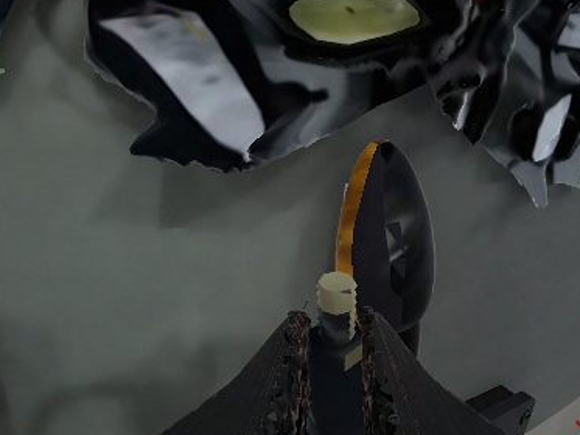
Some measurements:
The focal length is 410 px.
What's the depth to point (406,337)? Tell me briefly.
Judging by eye, point (406,337) is 5.8in from the camera.
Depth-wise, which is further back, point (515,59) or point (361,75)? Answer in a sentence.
Of point (515,59) and point (361,75), the one sitting further away is point (515,59).
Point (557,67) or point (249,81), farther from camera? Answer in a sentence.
Between point (557,67) and point (249,81), the more distant from the lens is point (557,67).
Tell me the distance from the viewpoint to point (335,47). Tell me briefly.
From the lens, point (335,47) is about 4.6in away.
